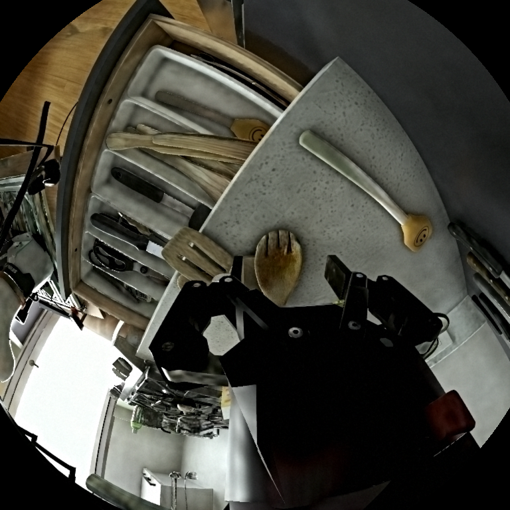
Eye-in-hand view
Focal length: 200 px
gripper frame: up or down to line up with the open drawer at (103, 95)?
Up
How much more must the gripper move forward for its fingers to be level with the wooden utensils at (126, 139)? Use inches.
5.6 in
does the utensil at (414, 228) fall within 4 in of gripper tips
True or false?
False
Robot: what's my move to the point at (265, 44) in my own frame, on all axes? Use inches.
Left by 0.3 in / up by 10.5 in / forward by 4.1 in
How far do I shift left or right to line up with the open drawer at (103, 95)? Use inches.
Left by 9.2 in
